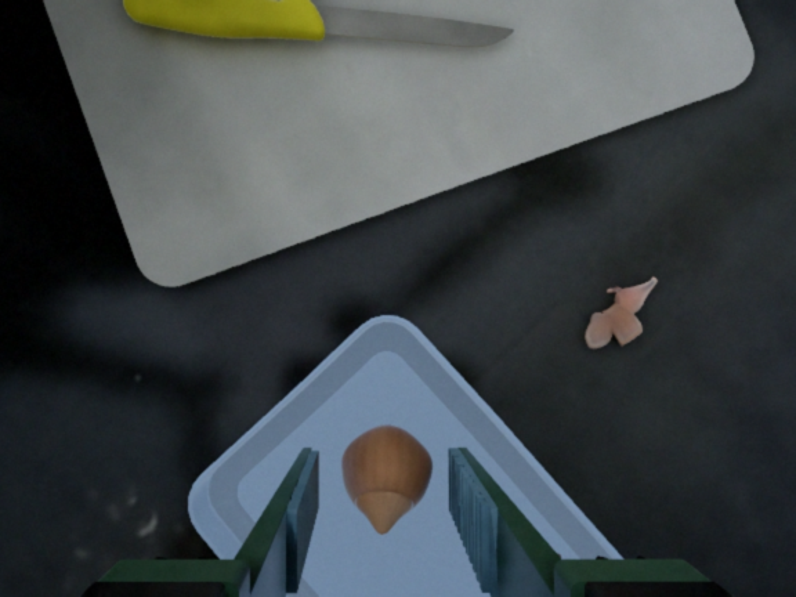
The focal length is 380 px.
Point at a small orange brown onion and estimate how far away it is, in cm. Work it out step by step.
Pixel: (391, 480)
Edges: (355, 439), (415, 506)
Size in the image = sqrt((415 - 355)^2 + (506 - 439)^2) = 90 px
Physical size ≈ 3.3 cm
Distance = focal length * physical size / size in the image = 380 * 3.3 / 90 = 13.9 cm
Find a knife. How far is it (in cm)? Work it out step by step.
Pixel: (317, 20)
Edges: (128, 14), (508, 28)
Size in the image = sqrt((508 - 128)^2 + (28 - 14)^2) = 380 px
Physical size ≈ 17.6 cm
Distance = focal length * physical size / size in the image = 380 * 17.6 / 380 = 17.6 cm
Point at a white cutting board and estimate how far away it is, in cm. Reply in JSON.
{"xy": [210, 199], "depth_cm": 18.0}
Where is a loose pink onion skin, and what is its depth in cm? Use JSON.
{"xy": [600, 328], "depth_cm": 17.9}
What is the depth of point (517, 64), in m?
0.182
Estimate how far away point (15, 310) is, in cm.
18.3
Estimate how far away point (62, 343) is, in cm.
18.3
